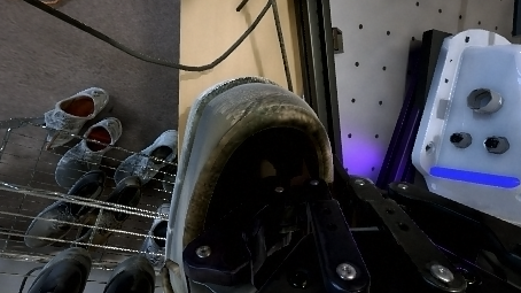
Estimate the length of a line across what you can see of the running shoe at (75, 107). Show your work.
Physical size ≈ 9.5 cm
Edges: (67, 98), (87, 121)
Apparent size = sqrt((87 - 67)^2 + (121 - 98)^2) = 30 px
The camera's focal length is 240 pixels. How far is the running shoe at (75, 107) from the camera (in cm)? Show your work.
Depth = focal length * physical size / apparent size = 240 * 9.5 / 30 = 76.0 cm
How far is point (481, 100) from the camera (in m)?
0.247
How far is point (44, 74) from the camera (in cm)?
79.8
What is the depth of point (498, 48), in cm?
24.5
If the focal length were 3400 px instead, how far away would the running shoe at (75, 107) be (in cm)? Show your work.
Depth = focal length * physical size / apparent size = 3400 * 9.5 / 30 = 1076.7 cm
